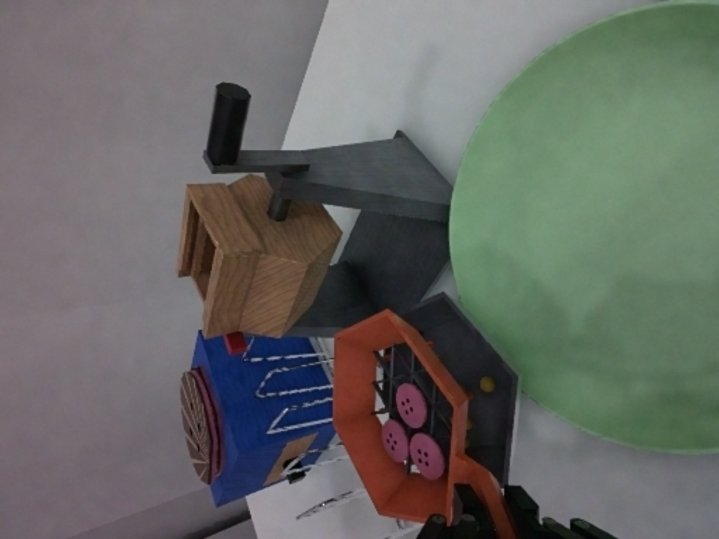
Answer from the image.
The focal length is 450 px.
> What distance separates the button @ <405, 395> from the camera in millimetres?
238 mm
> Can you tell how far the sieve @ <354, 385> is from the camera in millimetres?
274 mm
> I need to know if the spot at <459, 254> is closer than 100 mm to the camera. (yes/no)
no
